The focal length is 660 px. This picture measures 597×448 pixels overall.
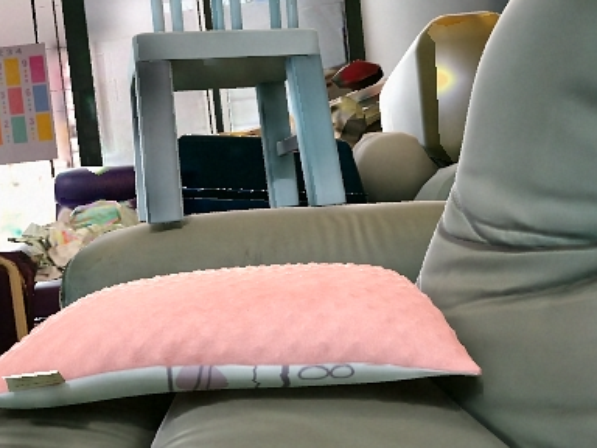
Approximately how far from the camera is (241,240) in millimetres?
968

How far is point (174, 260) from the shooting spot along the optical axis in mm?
946

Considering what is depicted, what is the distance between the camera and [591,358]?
1.577ft

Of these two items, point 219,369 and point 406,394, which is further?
point 406,394

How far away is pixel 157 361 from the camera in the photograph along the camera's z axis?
0.56 metres

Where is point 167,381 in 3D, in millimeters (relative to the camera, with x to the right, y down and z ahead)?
(-114, 136, 571)

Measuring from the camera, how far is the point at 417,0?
2.55 metres

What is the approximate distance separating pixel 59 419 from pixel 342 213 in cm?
55.2

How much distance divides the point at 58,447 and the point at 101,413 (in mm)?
81

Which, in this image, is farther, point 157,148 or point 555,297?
point 157,148

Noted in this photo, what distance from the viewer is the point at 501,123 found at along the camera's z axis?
66.7cm

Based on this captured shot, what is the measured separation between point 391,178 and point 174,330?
1.07 meters

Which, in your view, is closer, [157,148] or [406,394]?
[406,394]

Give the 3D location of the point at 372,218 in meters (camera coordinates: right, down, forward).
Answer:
(0.111, -0.008, 0.996)

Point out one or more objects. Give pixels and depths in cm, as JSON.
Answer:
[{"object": "pink pillow", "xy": [327, 315], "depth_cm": 57.7}]

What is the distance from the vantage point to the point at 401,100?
5.724 ft

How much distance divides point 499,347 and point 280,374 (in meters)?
0.19

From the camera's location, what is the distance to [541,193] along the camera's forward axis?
1.901 ft
